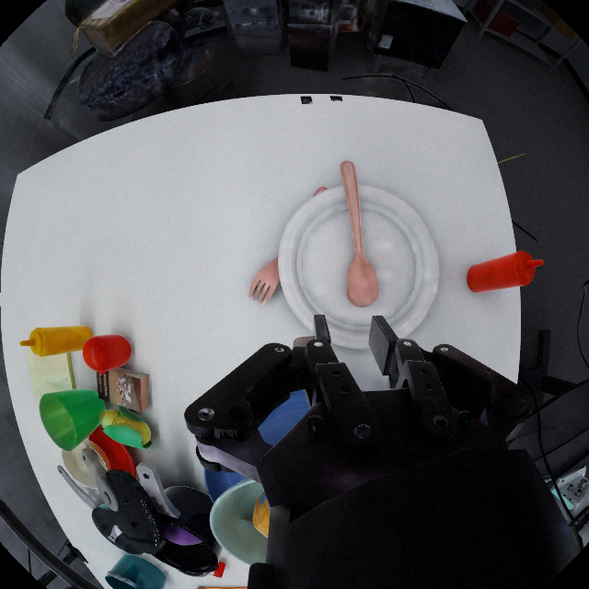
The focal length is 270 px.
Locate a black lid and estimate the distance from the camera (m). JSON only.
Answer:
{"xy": [120, 490], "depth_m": 0.203}

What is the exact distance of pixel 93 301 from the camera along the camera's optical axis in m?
0.288

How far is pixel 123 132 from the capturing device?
297 mm

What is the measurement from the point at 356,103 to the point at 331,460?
39.0 centimetres

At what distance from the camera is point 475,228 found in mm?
282

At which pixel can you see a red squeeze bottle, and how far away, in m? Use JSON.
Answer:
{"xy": [503, 268], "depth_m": 0.207}

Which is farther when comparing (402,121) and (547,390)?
(547,390)

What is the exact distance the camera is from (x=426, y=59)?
899 millimetres

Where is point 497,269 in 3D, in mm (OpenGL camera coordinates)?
(210, 26, -218)

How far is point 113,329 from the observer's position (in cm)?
28.6

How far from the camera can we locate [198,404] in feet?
0.258

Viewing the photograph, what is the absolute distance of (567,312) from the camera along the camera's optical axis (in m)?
1.019

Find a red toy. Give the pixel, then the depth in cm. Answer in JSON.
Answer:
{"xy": [102, 359], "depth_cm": 22.9}

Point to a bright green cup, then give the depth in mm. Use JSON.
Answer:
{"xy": [78, 416], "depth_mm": 216}

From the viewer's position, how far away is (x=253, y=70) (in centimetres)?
110.1

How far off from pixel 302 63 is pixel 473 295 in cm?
146.6

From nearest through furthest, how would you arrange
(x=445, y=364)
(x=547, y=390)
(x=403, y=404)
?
(x=403, y=404)
(x=445, y=364)
(x=547, y=390)

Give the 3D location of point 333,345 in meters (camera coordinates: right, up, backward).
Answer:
(0.042, -0.055, -0.281)

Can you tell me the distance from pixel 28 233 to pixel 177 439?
17.51 inches

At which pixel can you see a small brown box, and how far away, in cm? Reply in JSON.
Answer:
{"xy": [136, 398], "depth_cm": 26.3}

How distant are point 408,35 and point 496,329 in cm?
143.9

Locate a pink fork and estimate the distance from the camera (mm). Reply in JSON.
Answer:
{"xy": [266, 273], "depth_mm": 270}

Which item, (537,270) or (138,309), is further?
(537,270)
